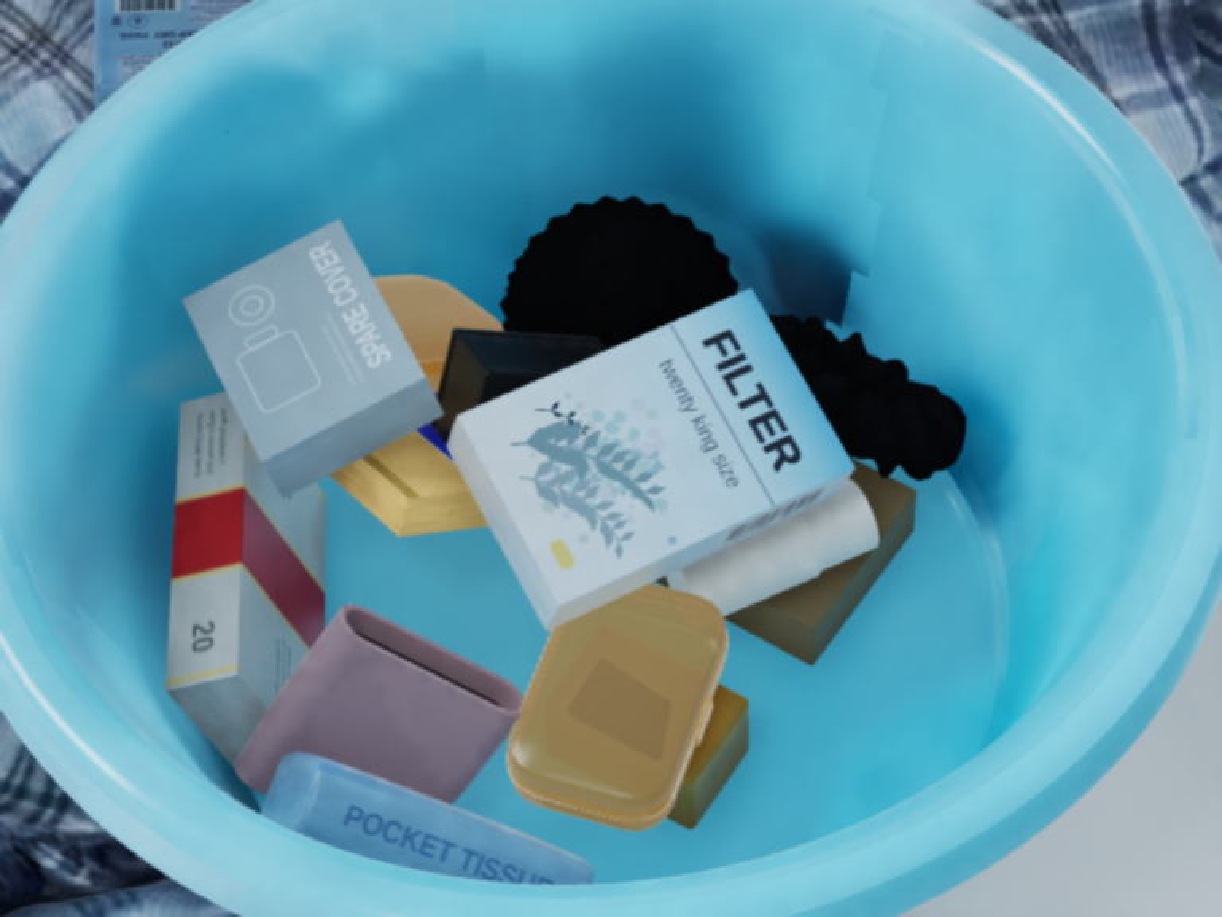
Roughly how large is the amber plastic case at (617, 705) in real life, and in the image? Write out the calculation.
True size: about 6.4 cm
Endpoints: (574, 816), (663, 587)
Size in pixels = sqrt((663 - 574)^2 + (816 - 587)^2) = 246 px
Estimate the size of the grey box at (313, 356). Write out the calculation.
True size: about 4.7 cm
Endpoints: (230, 400), (392, 316)
Size in pixels = sqrt((392 - 230)^2 + (400 - 316)^2) = 182 px
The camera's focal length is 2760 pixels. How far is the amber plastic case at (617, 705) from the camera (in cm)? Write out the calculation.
Depth = focal length * true size / size in pixels = 2760 * 6.4 / 246 = 71.8 cm
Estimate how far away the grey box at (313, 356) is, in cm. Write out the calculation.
Depth = focal length * true size / size in pixels = 2760 * 4.7 / 182 = 71.3 cm
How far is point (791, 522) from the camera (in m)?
0.726
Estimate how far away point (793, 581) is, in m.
0.729
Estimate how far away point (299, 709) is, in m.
0.684
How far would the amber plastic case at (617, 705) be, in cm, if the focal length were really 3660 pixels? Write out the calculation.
Depth = focal length * true size / size in pixels = 3660 * 6.4 / 246 = 95.2 cm
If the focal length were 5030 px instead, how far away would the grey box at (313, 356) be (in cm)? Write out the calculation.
Depth = focal length * true size / size in pixels = 5030 * 4.7 / 182 = 129.9 cm
